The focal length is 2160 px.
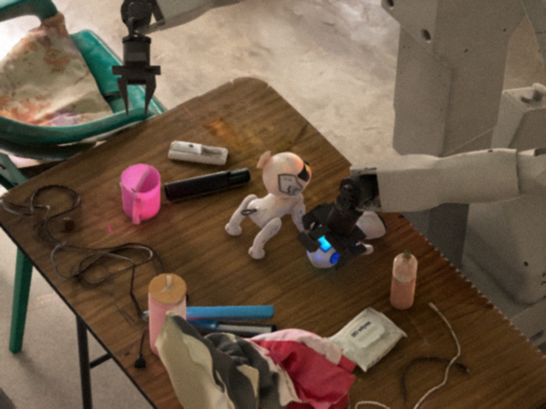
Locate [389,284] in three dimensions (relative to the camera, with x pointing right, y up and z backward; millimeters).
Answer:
(241, -165, -4483)

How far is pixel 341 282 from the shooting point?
14.710 feet

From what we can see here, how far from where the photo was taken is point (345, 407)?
4.149 metres

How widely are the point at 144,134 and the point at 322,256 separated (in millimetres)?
548

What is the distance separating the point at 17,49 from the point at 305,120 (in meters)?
0.770

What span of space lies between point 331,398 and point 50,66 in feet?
4.456

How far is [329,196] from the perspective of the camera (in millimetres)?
4638

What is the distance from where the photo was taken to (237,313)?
4345 millimetres

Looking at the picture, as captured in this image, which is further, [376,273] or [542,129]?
[542,129]

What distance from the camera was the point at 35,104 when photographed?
5063mm

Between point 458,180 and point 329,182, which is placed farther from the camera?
point 329,182

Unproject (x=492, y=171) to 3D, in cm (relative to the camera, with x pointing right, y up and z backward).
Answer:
(42.8, 6.4, -421.8)

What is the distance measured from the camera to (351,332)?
14.273 ft

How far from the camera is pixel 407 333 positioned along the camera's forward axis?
4.400 metres

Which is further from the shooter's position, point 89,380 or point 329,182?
point 89,380

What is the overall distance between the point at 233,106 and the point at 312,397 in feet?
2.997

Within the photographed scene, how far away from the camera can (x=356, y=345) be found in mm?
4330
